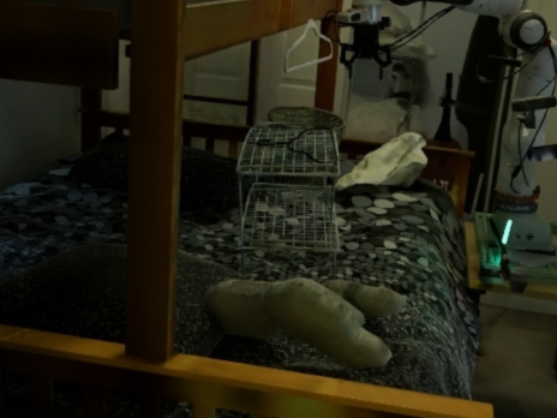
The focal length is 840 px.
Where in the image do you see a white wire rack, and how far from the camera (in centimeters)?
(288, 131), 244.1 centimeters

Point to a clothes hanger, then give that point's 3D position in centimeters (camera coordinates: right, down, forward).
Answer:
(310,21), at (10.2, -59.9, 267.6)

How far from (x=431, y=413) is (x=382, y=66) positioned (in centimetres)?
134.6

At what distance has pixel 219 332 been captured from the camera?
1.774m

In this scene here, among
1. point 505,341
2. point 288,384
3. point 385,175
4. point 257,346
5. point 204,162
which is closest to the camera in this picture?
point 288,384

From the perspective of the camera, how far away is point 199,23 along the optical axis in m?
1.543

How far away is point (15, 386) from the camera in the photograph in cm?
159.1

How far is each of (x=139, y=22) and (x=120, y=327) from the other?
0.600 m

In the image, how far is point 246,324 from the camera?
1766 millimetres

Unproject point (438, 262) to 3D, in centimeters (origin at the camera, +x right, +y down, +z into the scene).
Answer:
(49.6, 16.5, 257.6)

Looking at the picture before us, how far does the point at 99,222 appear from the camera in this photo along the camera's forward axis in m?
2.550

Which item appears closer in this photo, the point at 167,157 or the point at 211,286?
the point at 167,157

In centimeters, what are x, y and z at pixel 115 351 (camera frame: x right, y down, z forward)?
(-28.2, 24.7, 145.4)

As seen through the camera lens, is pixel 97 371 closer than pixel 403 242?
Yes

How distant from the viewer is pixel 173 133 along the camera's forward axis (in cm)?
131.5

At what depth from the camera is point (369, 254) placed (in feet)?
8.035

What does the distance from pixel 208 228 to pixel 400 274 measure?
2.132 feet

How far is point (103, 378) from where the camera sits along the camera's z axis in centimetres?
146.1

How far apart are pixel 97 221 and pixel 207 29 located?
1116mm
